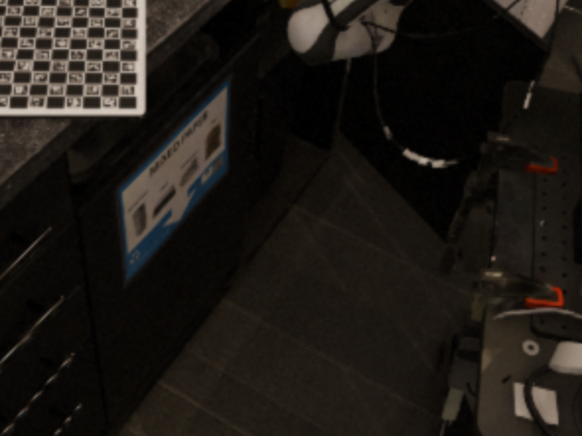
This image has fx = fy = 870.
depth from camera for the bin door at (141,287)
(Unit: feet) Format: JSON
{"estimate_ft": 4.7}
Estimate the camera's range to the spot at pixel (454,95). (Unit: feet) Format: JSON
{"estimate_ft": 5.5}
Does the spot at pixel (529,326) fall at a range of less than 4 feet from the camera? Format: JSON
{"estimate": true}
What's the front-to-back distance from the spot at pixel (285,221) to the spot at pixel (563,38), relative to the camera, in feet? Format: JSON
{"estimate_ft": 1.7}
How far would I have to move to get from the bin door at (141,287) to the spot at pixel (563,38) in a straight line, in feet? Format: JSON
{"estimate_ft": 5.5}
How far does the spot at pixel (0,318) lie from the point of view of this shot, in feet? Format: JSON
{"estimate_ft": 3.5}
